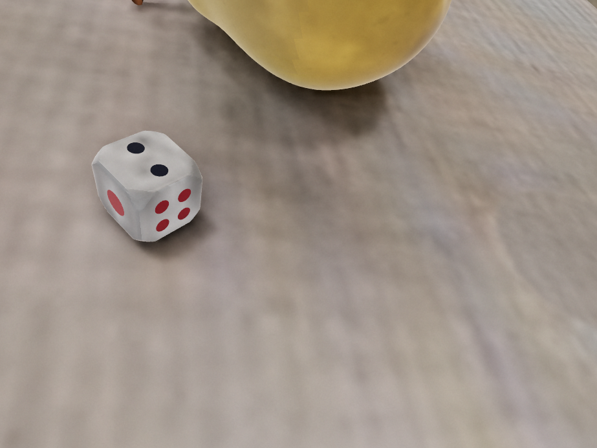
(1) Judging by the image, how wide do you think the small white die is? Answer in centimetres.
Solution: 2.2
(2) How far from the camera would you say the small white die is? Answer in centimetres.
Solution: 7.6
